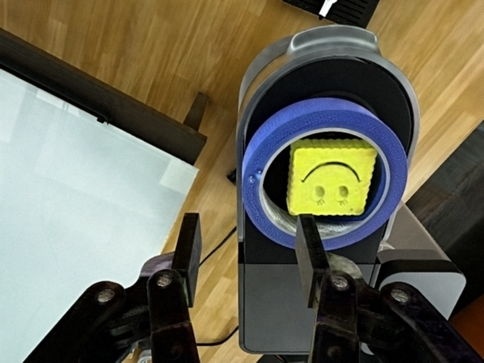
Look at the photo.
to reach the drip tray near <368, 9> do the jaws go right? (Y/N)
Y.
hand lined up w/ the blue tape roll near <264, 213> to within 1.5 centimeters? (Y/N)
N.
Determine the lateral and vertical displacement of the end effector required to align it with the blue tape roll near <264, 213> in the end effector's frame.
Right 1.1 centimeters and down 2.3 centimeters.
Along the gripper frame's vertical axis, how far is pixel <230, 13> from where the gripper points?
Up 8.2 centimeters.
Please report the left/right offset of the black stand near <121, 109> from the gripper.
Left 12.4 centimeters.
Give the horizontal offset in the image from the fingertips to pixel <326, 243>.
Right 5.6 centimeters.
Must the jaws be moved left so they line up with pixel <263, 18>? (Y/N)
N.
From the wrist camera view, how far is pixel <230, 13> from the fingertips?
Approximately 38.7 centimeters.
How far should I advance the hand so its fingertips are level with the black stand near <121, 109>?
Approximately 18.0 centimeters.
